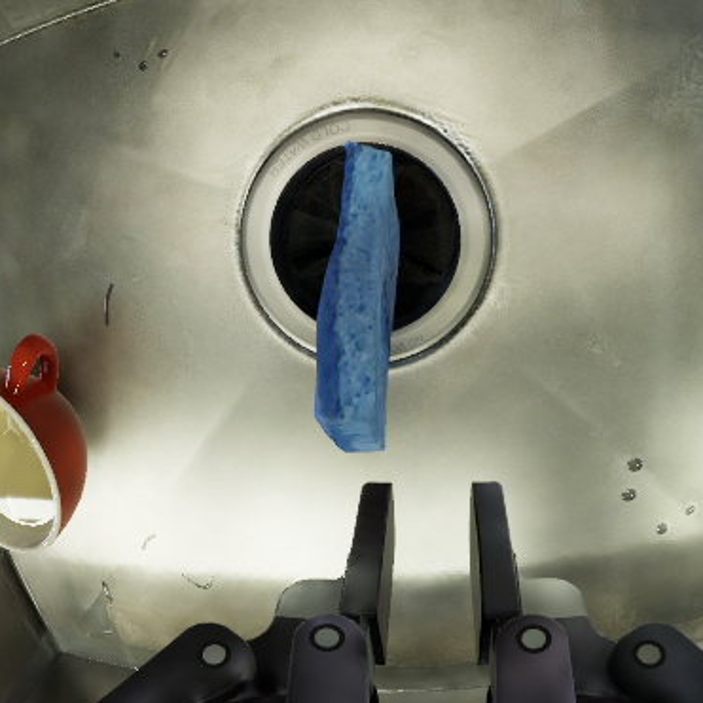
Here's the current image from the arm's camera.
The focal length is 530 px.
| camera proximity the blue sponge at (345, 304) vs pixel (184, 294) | The blue sponge at (345, 304) |
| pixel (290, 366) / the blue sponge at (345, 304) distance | 9.2 centimetres |
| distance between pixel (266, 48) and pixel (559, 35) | 13.3 centimetres |
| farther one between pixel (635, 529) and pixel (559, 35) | Pixel (635, 529) |
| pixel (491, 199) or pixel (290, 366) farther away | Pixel (290, 366) |
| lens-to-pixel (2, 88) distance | 22.8 centimetres |
